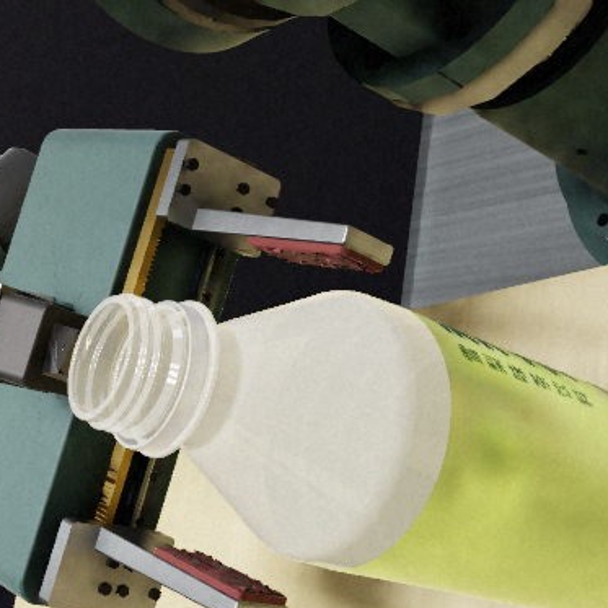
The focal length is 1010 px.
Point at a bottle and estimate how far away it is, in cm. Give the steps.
Location: (520, 494)
Endpoints: (389, 580), (470, 335)
Apparent size = √((470 − 389)² + (580 − 335)²) = 258 px
Physical size ≈ 5.8 cm
Depth = focal length × physical size ÷ apparent size = 1010 × 5.8 ÷ 258 = 22.7 cm
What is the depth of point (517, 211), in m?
1.487
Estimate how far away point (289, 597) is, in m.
0.467
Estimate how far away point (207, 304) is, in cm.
32.5
